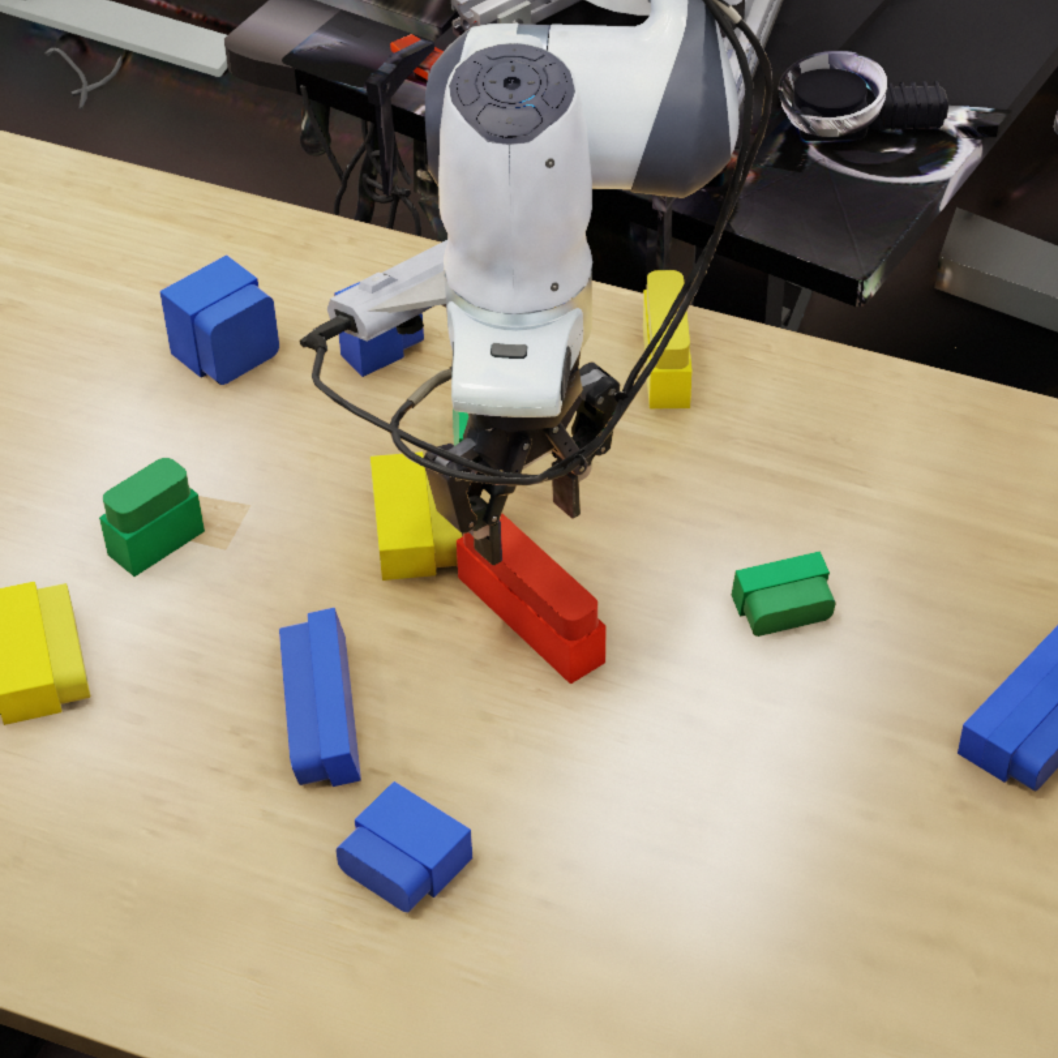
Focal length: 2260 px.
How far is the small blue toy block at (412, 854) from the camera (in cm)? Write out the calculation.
Physical size ≈ 7.1 cm
Endpoints: (355, 818), (451, 879)
Size in pixels = √((451 − 355)² + (879 − 818)²) = 114 px
Distance = focal length × physical size ÷ size in pixels = 2260 × 7.1 ÷ 114 = 140.8 cm
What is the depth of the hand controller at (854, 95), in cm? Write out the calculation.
Physical size ≈ 14.4 cm
Endpoints: (780, 95), (946, 95)
Size in pixels = 946 − 780 = 166 px
Distance = focal length × physical size ÷ size in pixels = 2260 × 14.4 ÷ 166 = 196.0 cm
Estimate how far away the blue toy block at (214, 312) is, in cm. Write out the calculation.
Physical size ≈ 8.4 cm
Endpoints: (192, 272), (246, 371)
Size in pixels = √((246 − 192)² + (371 − 272)²) = 113 px
Distance = focal length × physical size ÷ size in pixels = 2260 × 8.4 ÷ 113 = 168.0 cm
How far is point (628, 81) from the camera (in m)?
1.31
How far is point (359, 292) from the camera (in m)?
1.39
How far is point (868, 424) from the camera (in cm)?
170.8
